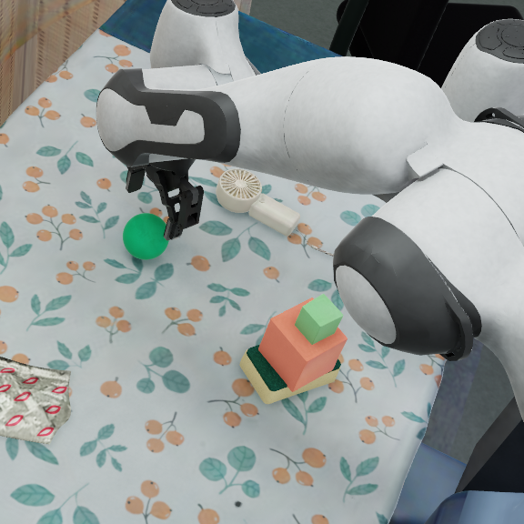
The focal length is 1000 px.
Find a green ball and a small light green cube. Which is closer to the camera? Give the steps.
Green ball: pixel (145, 231), depth ≈ 131.1 cm
Small light green cube: pixel (316, 320), depth ≈ 116.0 cm
Depths: 116.0 < 131.1
Answer: small light green cube
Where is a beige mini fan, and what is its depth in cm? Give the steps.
Position in the image: (239, 185)
Edges: (218, 181), (300, 218)
Apparent span = √((300 - 218)² + (218 - 181)²) = 90 px
Actual span ≈ 12.7 cm
Depth = focal length · actual span / apparent span = 1000 · 12.7 / 90 = 141.1 cm
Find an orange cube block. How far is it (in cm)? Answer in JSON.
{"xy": [279, 349], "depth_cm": 120.6}
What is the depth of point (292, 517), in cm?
114.7
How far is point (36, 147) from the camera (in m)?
1.456
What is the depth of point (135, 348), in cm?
125.9
